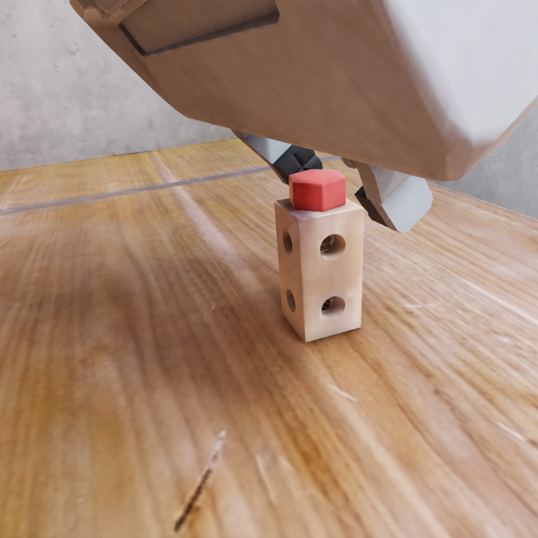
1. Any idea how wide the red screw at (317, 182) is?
2.4 centimeters.
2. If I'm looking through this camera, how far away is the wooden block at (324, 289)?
19.2 centimeters.
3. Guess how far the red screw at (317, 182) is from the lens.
17.6 centimeters.
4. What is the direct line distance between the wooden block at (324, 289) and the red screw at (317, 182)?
4.7 centimeters.
